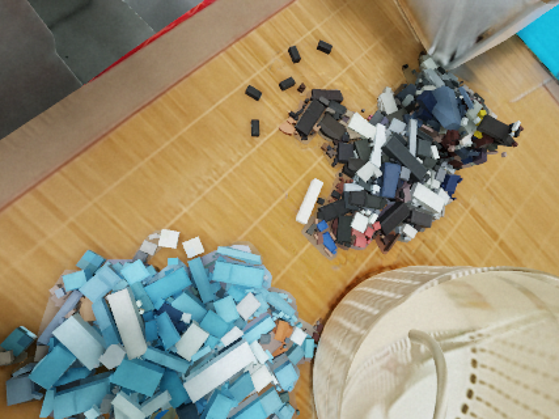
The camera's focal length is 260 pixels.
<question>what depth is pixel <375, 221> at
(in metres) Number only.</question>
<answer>0.285</answer>
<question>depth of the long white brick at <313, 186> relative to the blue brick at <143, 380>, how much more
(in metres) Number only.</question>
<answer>0.076</answer>
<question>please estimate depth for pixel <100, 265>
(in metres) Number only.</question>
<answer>0.220</answer>
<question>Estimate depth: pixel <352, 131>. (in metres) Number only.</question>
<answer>0.295</answer>
